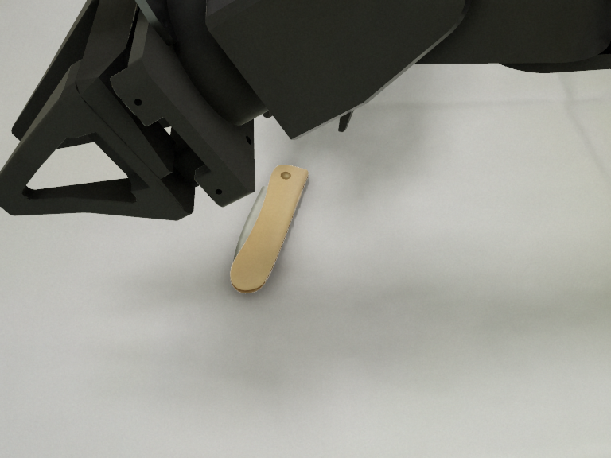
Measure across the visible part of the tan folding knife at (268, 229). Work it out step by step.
Physical size ≈ 2.8 cm
Edges: (246, 220), (286, 236)
Apparent size = √((286 − 246)² + (236 − 220)²) = 43 px
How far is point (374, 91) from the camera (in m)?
0.258
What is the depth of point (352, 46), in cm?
24.6
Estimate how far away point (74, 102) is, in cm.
24.8
